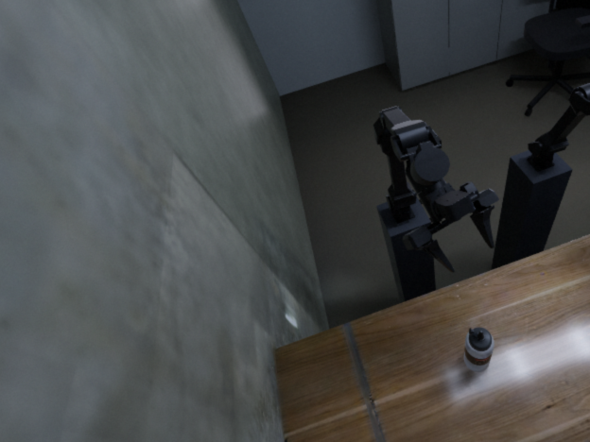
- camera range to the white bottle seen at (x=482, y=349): 0.761 m.
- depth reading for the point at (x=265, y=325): 1.091 m.
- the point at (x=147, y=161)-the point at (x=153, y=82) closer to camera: The point at (x=147, y=161).
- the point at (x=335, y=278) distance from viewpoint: 2.159 m.
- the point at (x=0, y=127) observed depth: 0.489 m.
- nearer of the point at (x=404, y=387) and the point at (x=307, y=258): The point at (x=404, y=387).
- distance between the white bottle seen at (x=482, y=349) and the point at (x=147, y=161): 0.777 m.
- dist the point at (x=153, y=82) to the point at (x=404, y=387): 0.937 m.
